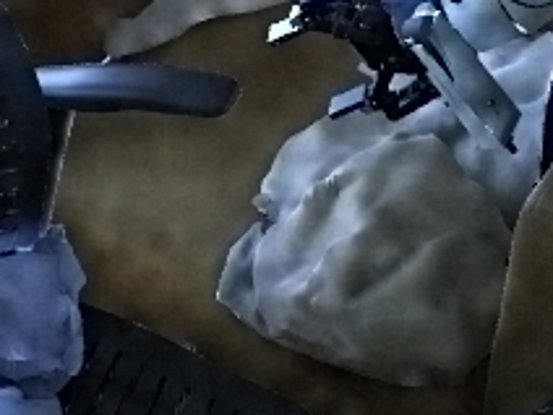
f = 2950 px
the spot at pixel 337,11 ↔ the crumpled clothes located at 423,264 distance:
0.4 meters
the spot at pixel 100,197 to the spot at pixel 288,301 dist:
0.3 meters
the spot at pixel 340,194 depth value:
2.8 meters
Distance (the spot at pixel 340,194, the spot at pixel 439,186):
0.1 meters
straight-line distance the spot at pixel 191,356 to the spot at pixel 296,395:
0.2 meters
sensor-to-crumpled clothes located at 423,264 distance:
2.8 meters
